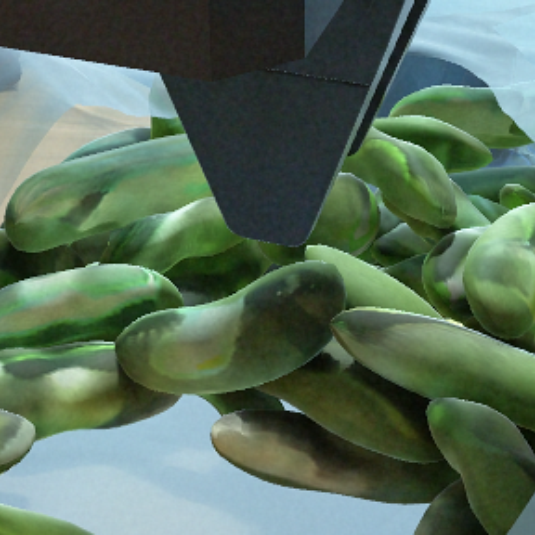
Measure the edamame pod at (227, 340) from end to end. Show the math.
Actual span ≈ 3.6 cm
Opposite edges: (128, 376), (345, 299)
Span in the image = √((345 − 128)² + (376 − 299)²) = 230 px
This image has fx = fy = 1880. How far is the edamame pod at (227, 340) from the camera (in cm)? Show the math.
Depth = focal length × actual span / span in the image = 1880 × 3.6 / 230 = 29.4 cm
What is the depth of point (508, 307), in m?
0.277
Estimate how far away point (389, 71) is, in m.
0.258
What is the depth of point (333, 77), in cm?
22.2
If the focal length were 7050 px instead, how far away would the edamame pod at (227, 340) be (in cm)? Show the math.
Depth = focal length × actual span / span in the image = 7050 × 3.6 / 230 = 110.3 cm
